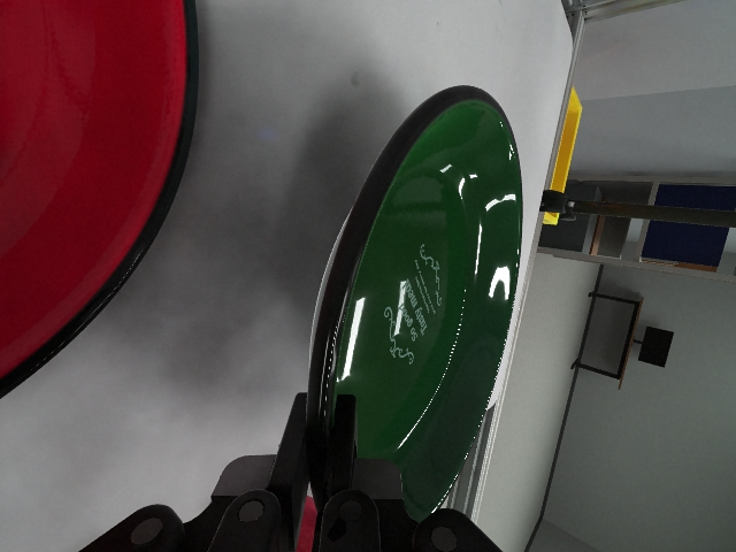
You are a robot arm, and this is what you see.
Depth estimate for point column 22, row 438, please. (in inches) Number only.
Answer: 4.8
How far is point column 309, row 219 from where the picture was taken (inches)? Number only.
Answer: 8.0
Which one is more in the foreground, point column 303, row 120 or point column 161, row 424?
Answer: point column 161, row 424
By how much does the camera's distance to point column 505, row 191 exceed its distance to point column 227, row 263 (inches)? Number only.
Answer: 2.3
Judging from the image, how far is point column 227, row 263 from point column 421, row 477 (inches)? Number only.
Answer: 6.5
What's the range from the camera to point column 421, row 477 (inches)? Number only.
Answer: 8.1
